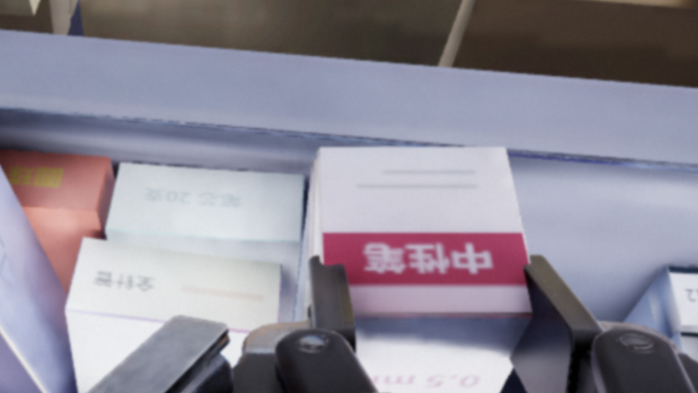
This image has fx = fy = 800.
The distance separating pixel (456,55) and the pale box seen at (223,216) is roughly 14 in.
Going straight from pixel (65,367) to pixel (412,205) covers 8 in.
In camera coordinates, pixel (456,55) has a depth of 23 in.
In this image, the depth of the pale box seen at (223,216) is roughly 11 in.
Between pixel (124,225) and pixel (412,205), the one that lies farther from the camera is pixel (124,225).
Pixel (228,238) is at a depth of 10 in.
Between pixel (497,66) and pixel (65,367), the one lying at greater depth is pixel (497,66).
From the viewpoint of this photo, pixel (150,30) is 22 in away.
